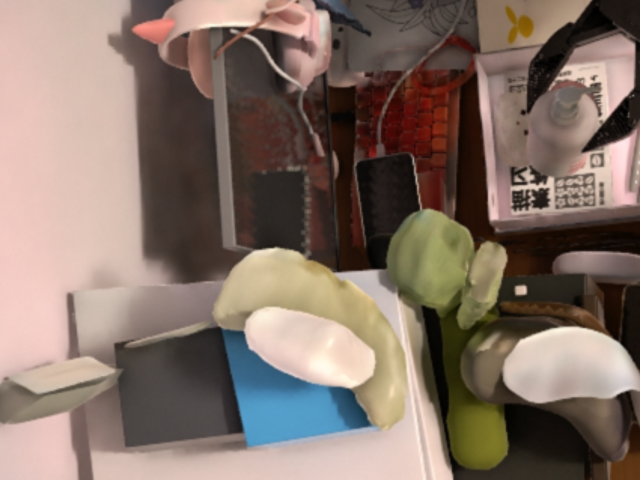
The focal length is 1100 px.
> Is the pink headset at (291, 38) less than 480 millimetres from the camera? True or false?
False.
> camera to the surface at (324, 182) distance pls
1279 millimetres.
> Could you estimate how far the surface at (413, 249) is from the camera?
846 millimetres.
> Is the surface at (568, 413) or is the surface at (285, 179) the farther one from the camera?
The surface at (285, 179).
> What's the length of the vector from the pink headset at (291, 38) to the surface at (324, 182)?
238 millimetres.
> Depth estimate for the surface at (300, 264), please.
805 millimetres.
> Give me the depth of the surface at (544, 238).
1333 millimetres.
> distance the surface at (222, 376) and the surface at (544, 238)
607 millimetres.
